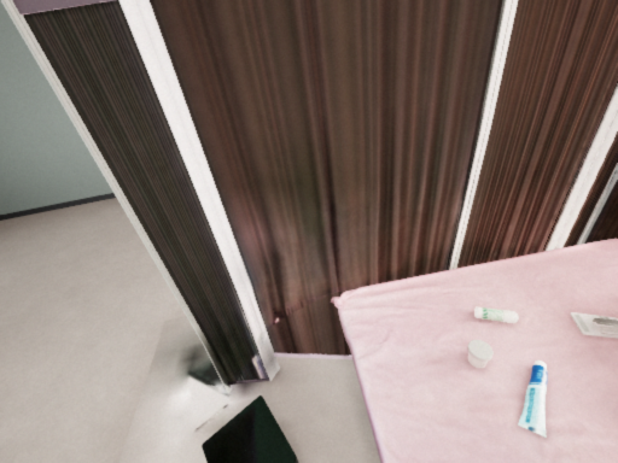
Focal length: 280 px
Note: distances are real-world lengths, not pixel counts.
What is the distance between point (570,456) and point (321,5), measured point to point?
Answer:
~1120 millimetres
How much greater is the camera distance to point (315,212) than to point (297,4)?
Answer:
Looks like 324 millimetres.
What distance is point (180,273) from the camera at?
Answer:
It's about 1081 millimetres away.
